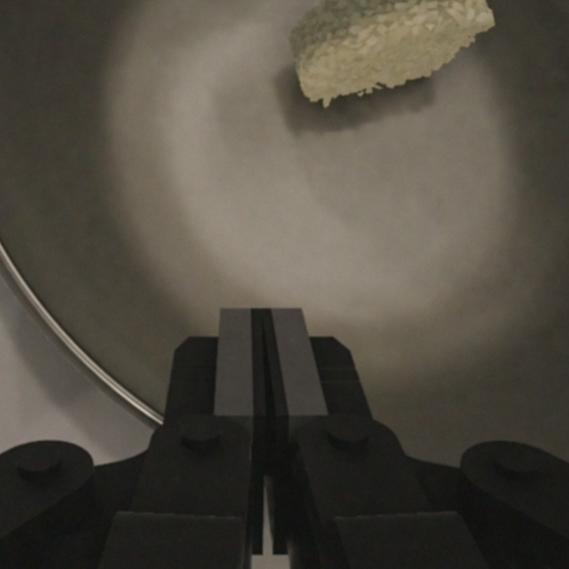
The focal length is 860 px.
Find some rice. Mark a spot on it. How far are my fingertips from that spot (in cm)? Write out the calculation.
Where the fingertips would meet: pixel (260, 378), depth ≈ 14.1 cm
Rice: pixel (412, 24), depth ≈ 22.4 cm
Ahead = object depth − fingertip depth = 22.4 − 14.1 = 8.3 cm
Right of the fingertips ≈ 4.3 cm
Down from the fingertips ≈ -8.2 cm
Distance = √(ahead² + right² + down²) = √(8.3² + 4.3² + (-8.2)²) = 12.4 cm
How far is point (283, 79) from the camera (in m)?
0.280
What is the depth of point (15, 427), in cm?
25.7
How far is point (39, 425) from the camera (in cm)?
25.7
